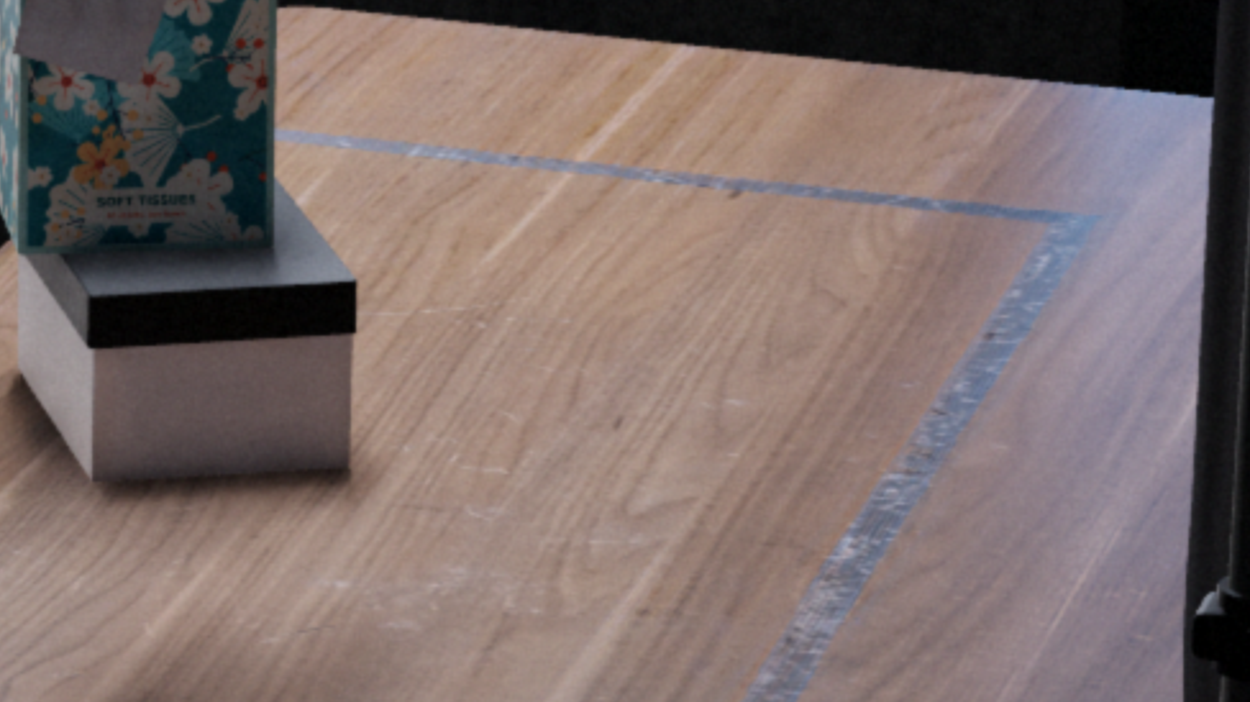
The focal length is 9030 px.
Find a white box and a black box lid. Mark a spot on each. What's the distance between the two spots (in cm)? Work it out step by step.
White box: at (190, 406), depth ≈ 385.1 cm
Black box lid: at (321, 290), depth ≈ 384.4 cm
Difference in the image plane ≈ 7.4 cm
Depth difference = 385.1 - 384.4 = 0.7 cm
Straight-line distance = sqrt(difference in the image plane^2 + depth difference^2) = sqrt(7.4^2 + 0.7^2) = 7.4 cm
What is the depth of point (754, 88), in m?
4.420
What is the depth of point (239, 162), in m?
3.873
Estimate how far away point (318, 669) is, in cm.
364.3
